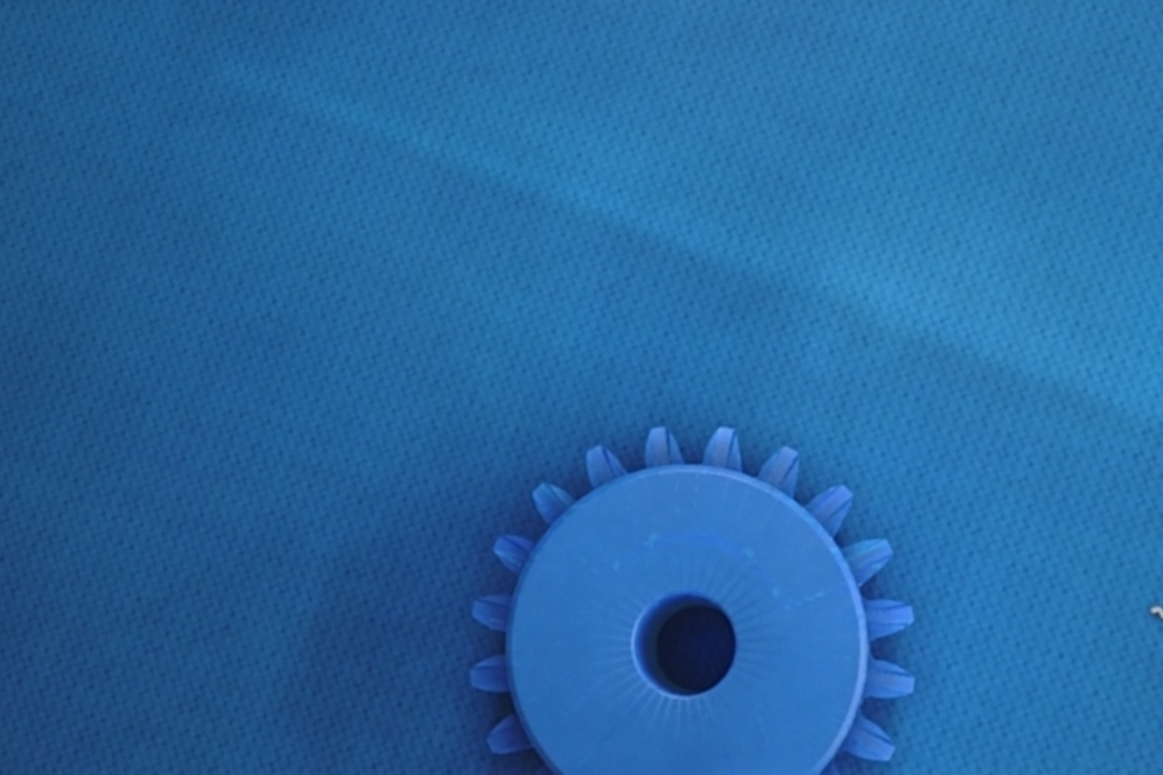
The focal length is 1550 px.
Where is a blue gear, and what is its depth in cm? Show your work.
Location: (663, 512)
Endpoints: (473, 600), (894, 600)
Size in pixels = 894 - 473 = 421 px
Real size ≈ 6.2 cm
Depth = focal length · real size / size in pixels = 1550 · 6.2 / 421 = 22.8 cm
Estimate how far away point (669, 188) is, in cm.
27.3
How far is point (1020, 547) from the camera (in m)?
0.258
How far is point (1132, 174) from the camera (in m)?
0.268
